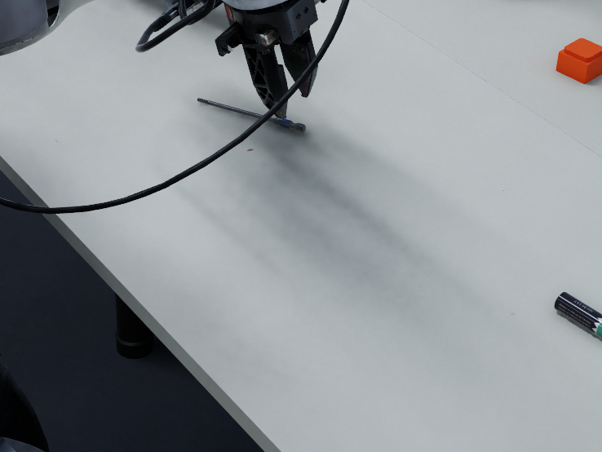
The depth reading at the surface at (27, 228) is 8.0 ft.
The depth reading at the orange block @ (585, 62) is 4.4 ft.
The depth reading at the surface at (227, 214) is 3.9 ft.
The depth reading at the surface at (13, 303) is 7.5 ft.
